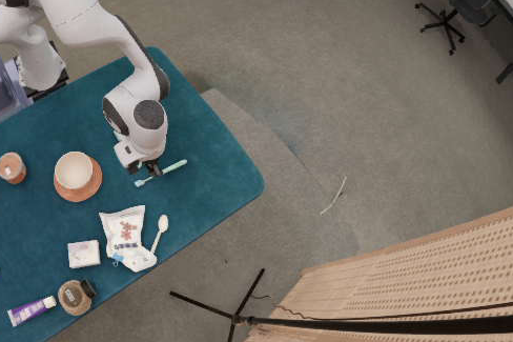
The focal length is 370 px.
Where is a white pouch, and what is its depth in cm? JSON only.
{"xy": [126, 241], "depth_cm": 105.4}
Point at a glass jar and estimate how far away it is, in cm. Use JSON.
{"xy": [72, 304], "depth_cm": 92.6}
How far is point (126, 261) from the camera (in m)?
1.040
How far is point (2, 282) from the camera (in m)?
0.948
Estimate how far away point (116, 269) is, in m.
1.051
